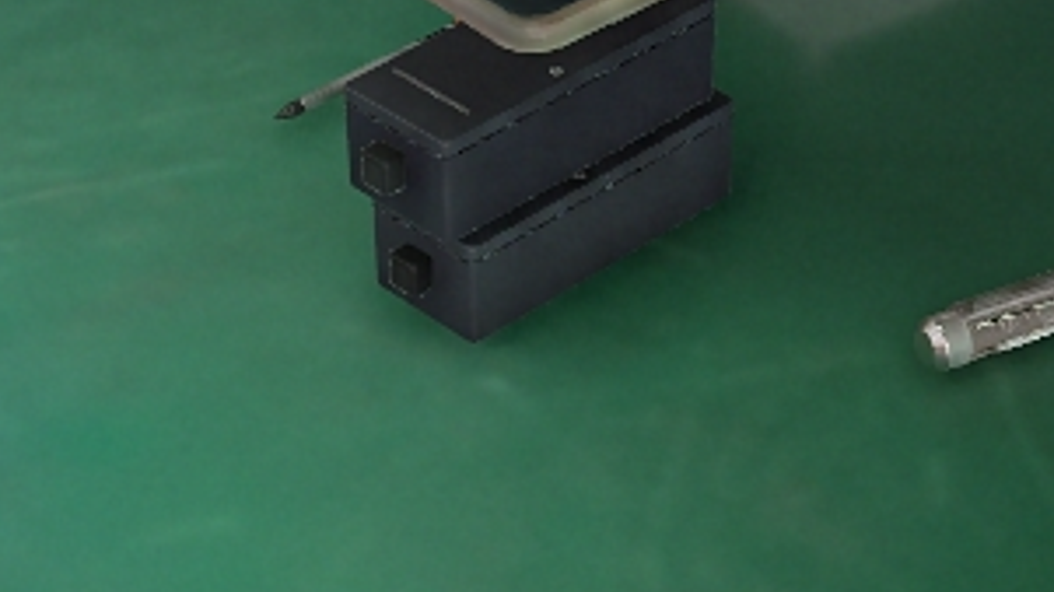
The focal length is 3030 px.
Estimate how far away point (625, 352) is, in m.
0.839
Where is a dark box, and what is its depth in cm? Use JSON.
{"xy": [646, 190], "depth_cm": 86.1}
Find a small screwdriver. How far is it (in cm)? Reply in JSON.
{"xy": [940, 341], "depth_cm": 81.2}
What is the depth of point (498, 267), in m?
0.834
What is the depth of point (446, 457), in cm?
81.1
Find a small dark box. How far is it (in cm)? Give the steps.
Pixel: (558, 138)
Edges: (350, 181), (707, 99)
Size in the image = √((707 − 350)² + (181 − 99)²) = 366 px
Actual size ≈ 10.8 cm
Distance = focal length × actual size ÷ size in the image = 3030 × 10.8 ÷ 366 = 89.4 cm
